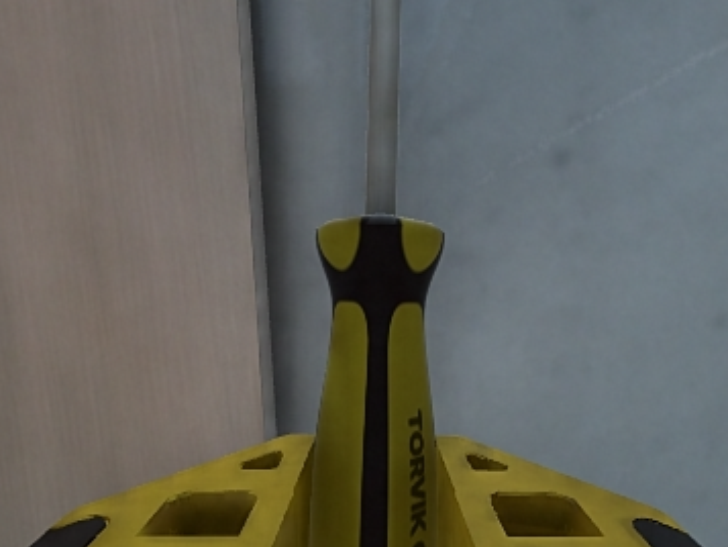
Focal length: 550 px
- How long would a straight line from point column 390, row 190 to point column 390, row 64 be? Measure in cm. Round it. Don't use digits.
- Two centimetres.
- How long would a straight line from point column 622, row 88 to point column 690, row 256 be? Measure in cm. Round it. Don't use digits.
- Five centimetres.
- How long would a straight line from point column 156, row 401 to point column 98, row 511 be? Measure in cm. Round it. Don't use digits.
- Six centimetres.
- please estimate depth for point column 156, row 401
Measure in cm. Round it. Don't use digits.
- Twelve centimetres.
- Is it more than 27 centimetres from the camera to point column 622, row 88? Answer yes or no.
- No.
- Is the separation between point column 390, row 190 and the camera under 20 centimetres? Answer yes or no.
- Yes.
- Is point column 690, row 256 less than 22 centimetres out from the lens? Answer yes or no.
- Yes.
